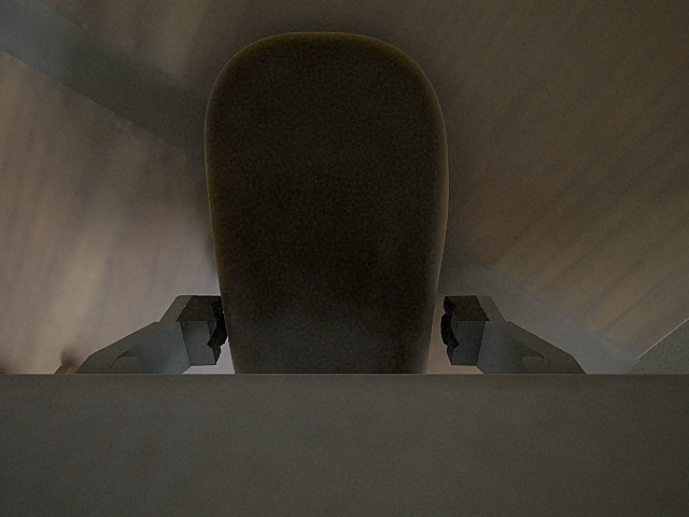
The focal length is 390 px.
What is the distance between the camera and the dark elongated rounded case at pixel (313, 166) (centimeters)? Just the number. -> 9.6
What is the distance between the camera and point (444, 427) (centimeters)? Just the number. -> 7.4
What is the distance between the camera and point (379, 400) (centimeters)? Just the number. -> 7.9
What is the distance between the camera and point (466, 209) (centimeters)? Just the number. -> 14.0
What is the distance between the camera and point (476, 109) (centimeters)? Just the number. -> 12.4
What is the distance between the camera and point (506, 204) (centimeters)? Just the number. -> 13.9
